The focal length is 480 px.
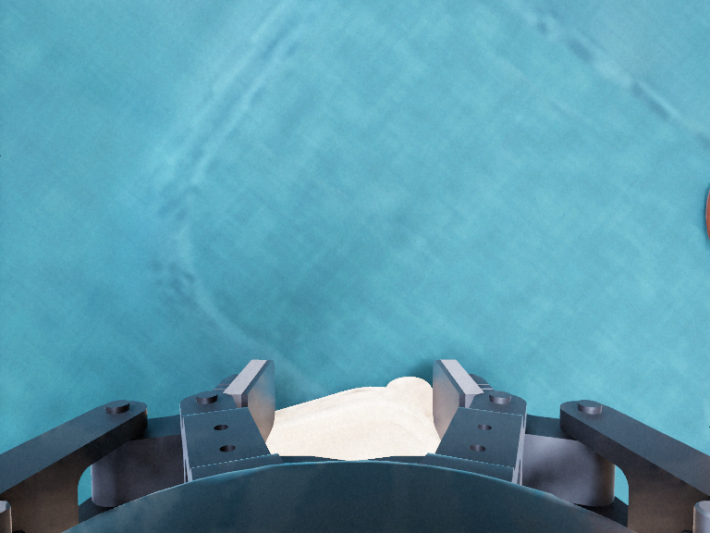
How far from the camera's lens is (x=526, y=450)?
106 mm

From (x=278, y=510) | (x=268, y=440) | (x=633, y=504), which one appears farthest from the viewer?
(x=268, y=440)

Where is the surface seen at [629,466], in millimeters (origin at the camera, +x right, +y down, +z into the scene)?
(50, 36, 88)

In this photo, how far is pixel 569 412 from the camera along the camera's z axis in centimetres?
10.6

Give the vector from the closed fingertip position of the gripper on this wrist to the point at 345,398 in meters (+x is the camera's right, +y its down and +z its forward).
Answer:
(-0.003, 0.004, 0.007)

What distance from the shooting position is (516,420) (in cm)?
8.8

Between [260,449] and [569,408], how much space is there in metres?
0.071

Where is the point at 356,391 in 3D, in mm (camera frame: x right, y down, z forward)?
(0, 42, 162)

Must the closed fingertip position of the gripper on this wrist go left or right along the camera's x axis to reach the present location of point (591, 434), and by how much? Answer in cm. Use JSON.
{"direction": "right", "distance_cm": 4.8}

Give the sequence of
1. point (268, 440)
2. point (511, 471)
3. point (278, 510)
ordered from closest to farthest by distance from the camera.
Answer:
point (278, 510) → point (511, 471) → point (268, 440)

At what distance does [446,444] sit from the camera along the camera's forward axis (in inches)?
3.07

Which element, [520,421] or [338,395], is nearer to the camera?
[520,421]

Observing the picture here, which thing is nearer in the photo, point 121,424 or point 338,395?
point 121,424

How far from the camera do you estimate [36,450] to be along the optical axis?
0.087 metres

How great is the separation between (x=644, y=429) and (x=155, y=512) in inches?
3.94

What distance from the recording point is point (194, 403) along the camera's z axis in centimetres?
11.1

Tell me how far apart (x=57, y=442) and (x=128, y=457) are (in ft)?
0.054

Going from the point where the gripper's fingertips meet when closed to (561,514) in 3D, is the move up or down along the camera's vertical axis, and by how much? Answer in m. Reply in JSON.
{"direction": "up", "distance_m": 0.027}

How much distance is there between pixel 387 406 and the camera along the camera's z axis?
0.157 metres

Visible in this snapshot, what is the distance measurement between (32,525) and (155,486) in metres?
0.029

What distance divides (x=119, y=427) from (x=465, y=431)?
0.069m

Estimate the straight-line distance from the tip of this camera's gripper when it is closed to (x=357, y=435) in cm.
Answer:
2.0

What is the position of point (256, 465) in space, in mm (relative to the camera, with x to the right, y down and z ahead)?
(-13, 27, 66)

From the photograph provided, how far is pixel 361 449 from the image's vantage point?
16.2cm

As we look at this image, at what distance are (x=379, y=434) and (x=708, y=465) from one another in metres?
0.101

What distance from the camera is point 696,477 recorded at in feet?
0.253
